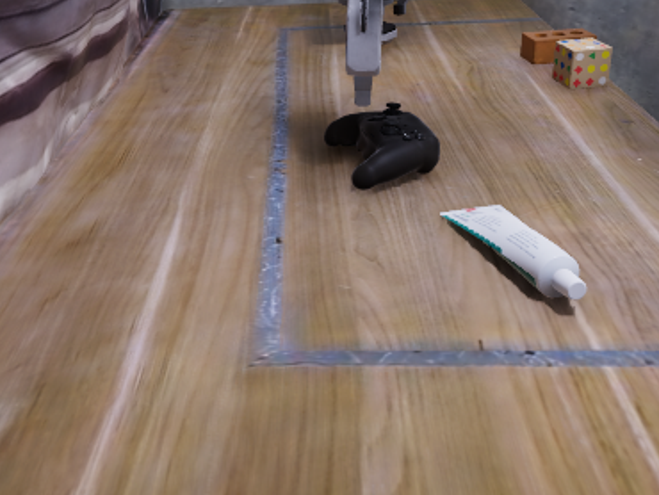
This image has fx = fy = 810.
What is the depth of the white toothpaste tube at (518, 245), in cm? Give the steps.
Actual size ~ 3.6 cm
Opposite edges: (506, 261), (531, 229)
Size in the image = sqrt((531 - 506)**2 + (261 - 229)**2) = 41 px
Depth = focal length * actual size / size in the image = 810 * 3.6 / 41 = 71.1 cm
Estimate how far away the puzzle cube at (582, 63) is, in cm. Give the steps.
Actual size ~ 7.5 cm
Opposite edges: (554, 63), (610, 63)
Size in the image = 610 - 554 = 56 px
Depth = focal length * actual size / size in the image = 810 * 7.5 / 56 = 108.5 cm
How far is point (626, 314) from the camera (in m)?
0.629
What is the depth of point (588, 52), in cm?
110.7
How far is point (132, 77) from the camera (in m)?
1.295
